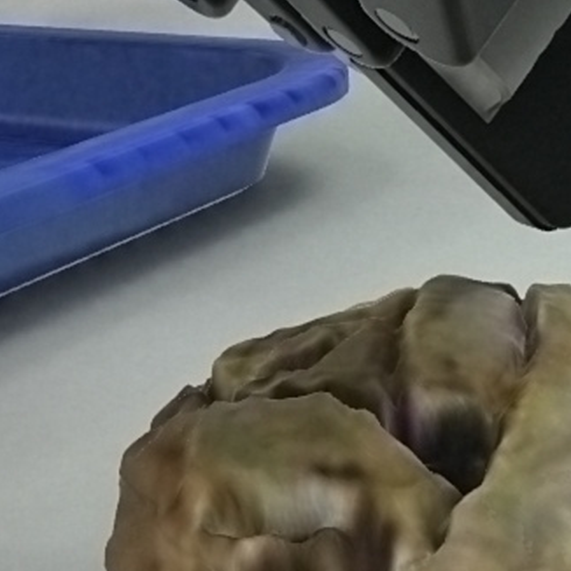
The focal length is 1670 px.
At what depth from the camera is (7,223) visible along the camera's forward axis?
13.17 inches

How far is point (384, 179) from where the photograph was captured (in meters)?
0.456

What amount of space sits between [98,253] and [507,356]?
0.219 m

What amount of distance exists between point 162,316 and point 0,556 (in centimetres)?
11.0

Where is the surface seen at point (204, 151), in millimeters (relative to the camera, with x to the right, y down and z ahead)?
(-18, -31, 386)

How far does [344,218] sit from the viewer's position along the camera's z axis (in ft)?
1.385

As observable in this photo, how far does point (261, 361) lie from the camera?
21.6cm

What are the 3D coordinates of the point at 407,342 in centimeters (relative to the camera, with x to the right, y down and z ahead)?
(1.5, 0.7, 20.1)

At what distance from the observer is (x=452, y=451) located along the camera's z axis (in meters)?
0.193

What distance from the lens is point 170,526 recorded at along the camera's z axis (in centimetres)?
20.0

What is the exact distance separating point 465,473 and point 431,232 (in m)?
0.215

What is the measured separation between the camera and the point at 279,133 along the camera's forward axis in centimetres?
51.7

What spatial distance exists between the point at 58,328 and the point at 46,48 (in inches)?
6.94

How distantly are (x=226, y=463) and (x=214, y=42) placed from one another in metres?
0.305

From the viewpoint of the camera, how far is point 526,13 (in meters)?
0.184

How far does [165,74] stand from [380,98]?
0.316 feet

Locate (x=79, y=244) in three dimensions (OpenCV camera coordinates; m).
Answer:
(-0.047, -0.009, 0.389)

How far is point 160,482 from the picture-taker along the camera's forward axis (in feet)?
0.670
